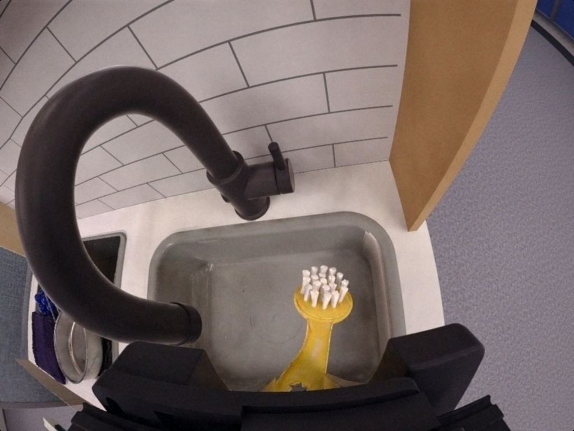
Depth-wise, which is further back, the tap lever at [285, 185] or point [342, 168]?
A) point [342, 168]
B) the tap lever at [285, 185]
A
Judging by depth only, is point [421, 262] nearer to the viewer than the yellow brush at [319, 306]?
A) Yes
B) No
B
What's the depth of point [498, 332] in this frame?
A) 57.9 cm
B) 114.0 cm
A
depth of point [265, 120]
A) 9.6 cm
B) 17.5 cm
B
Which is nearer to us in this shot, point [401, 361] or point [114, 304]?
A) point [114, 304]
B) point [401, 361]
B
